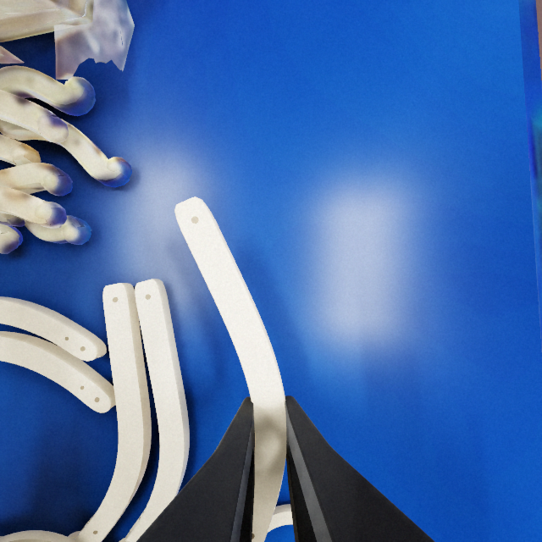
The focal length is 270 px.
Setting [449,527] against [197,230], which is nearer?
[197,230]

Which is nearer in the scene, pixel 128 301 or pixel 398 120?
pixel 128 301

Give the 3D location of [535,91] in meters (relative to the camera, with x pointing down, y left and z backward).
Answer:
(-0.103, -0.151, -0.155)

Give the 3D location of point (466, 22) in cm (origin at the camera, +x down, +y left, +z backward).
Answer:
(-14.4, -11.3, -15.6)

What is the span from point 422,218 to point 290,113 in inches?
3.62

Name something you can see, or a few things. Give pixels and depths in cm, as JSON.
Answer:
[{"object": "off-white curved strip", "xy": [116, 496], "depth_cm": 12.2}]

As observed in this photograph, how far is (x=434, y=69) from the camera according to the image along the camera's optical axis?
6.05 inches

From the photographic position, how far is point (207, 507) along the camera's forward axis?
0.05 meters

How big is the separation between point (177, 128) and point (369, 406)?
0.18 metres

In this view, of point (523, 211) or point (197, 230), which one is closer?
point (197, 230)

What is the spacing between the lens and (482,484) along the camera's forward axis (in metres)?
0.14

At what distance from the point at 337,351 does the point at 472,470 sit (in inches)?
3.60

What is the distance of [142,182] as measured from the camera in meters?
0.14

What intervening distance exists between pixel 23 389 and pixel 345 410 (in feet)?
0.53

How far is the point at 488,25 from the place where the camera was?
0.514 ft

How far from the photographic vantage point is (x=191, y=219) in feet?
0.30

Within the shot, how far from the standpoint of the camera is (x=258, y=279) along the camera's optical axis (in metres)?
0.14

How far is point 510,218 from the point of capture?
14.9cm
